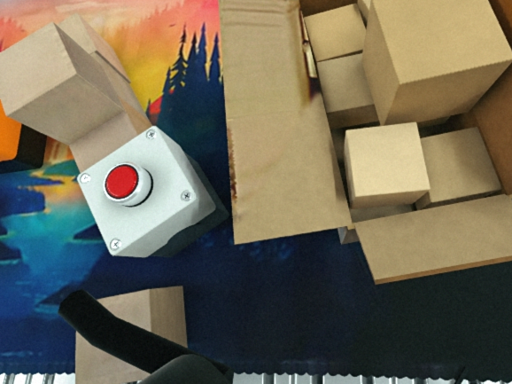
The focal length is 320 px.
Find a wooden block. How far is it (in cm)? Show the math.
Location: (73, 104)
Edges: (6, 115), (97, 61)
Size in pixels = √((97 - 6)² + (115 - 61)²) = 106 px
Physical size ≈ 8.8 cm
Distance from the camera = focal length × physical size / size in pixels = 320 × 8.8 / 106 = 26.6 cm
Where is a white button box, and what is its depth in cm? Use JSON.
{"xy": [135, 187], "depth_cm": 22.0}
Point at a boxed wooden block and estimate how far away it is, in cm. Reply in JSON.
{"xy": [415, 53], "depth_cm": 15.1}
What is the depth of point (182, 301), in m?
0.286
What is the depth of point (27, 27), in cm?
41.7
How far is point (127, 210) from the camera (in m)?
0.233
